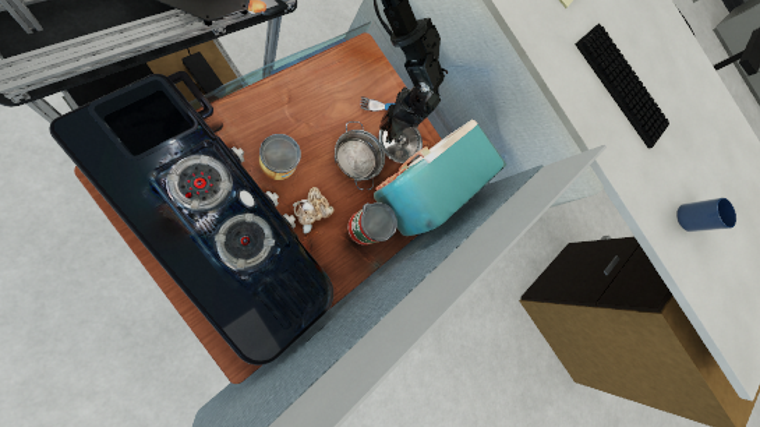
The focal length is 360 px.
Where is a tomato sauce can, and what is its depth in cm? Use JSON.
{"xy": [373, 222], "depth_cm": 60.5}
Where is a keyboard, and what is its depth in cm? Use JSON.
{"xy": [642, 101], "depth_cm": 99.4}
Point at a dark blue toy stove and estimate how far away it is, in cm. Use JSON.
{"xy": [140, 179], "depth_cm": 51.9}
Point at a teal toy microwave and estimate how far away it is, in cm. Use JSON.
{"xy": [416, 191], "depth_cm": 56.1}
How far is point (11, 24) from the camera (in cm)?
52.2
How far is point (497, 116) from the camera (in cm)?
76.6
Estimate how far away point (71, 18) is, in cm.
55.2
